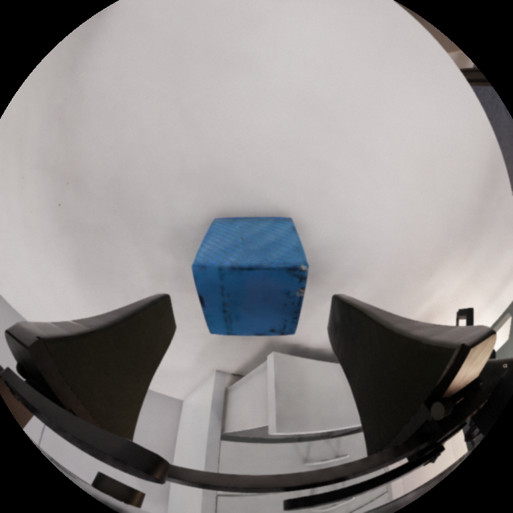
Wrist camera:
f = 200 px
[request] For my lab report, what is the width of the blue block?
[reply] 0.05m
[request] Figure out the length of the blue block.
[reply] 0.07m
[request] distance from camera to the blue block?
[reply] 0.08m
